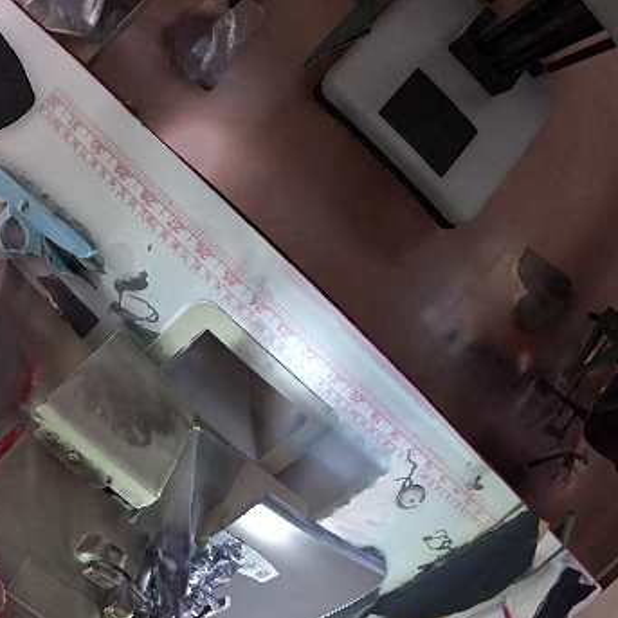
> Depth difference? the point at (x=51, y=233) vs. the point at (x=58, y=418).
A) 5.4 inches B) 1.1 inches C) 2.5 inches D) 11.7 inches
C
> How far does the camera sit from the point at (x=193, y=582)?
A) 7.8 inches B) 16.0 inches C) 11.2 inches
A
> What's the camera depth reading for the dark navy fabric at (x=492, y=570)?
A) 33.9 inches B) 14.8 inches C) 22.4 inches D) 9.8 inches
B
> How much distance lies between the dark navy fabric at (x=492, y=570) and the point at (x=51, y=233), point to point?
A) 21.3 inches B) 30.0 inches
A
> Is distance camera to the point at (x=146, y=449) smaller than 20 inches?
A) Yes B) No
A
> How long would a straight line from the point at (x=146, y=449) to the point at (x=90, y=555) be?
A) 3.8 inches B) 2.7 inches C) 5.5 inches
B
